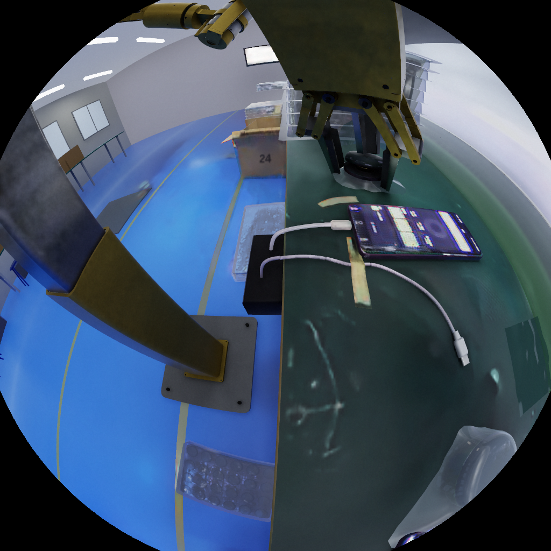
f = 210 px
Depth estimate for the white charging lead plug at 462,345, please. Tell me briefly.
Approximately 4.0 in.
how far away is the white charging cable at 437,302 from the camera in this shot
Tell me briefly.
About 5.0 in from the camera.
What depth does the camera see the surface at 287,409 at? Tell me briefly.
Somewhere near 4.2 in.
Could you figure out which of the phone at 447,239 and the surface at 149,341 is farther away? Answer in a sentence.
I'd go with the surface at 149,341.
Work out how far the surface at 361,156 is from the camera's viewpoint. Tell me briefly.
About 7.8 in from the camera.
